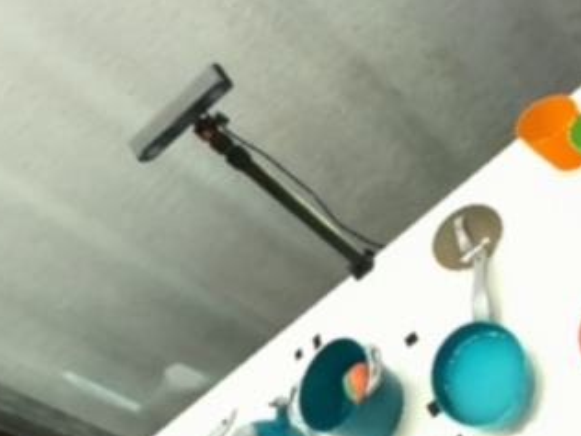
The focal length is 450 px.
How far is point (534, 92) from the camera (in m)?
1.128
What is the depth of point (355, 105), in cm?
108.6
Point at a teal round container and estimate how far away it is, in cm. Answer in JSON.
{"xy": [491, 392], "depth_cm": 48.3}
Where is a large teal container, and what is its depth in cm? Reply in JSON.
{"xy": [368, 431], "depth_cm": 51.3}
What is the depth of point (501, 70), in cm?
108.4
